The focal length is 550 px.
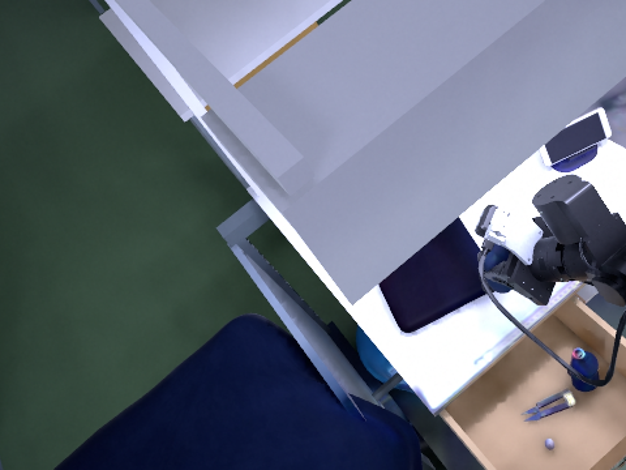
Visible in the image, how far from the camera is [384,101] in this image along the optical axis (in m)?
0.353

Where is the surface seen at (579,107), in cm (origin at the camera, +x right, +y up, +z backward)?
(23.1, 11.0, -46.8)

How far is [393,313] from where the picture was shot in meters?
0.901

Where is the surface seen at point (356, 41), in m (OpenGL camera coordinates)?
(0.031, 0.136, -0.388)

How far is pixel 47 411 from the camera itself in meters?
1.991

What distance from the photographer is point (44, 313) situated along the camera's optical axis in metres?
2.218

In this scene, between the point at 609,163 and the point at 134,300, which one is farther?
the point at 134,300

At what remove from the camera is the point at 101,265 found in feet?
7.358

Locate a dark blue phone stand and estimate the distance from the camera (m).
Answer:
(579, 158), 0.938 m

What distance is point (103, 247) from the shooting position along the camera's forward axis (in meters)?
2.286

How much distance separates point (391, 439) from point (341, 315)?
90.0cm

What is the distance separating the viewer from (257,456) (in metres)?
0.898

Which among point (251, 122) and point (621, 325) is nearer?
point (251, 122)

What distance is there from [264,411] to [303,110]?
69.1cm

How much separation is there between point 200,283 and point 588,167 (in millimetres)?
1444

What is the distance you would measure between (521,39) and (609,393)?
0.772 meters

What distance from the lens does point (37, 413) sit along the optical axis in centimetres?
200.3

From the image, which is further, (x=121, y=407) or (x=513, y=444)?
(x=121, y=407)
